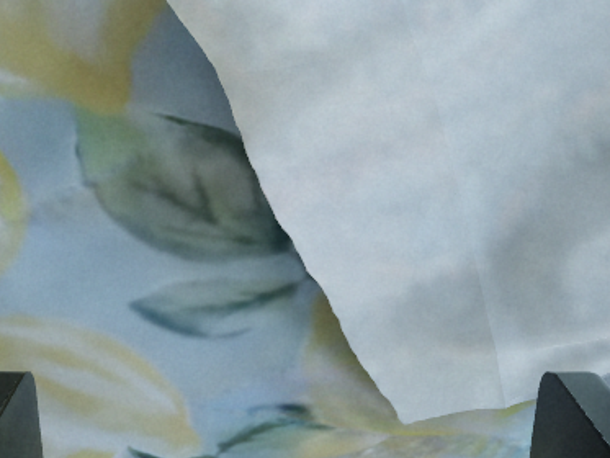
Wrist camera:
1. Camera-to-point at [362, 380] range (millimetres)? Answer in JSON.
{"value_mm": 232}
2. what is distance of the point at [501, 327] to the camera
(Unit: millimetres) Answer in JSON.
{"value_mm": 200}
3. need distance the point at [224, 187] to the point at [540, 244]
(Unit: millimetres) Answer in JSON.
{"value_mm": 74}
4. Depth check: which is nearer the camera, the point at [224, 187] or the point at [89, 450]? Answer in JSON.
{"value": "point at [224, 187]"}
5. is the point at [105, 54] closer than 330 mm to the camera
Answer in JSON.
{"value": true}
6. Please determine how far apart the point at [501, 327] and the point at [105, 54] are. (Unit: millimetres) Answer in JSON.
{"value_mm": 113}
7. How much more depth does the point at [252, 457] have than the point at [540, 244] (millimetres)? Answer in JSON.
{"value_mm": 62}
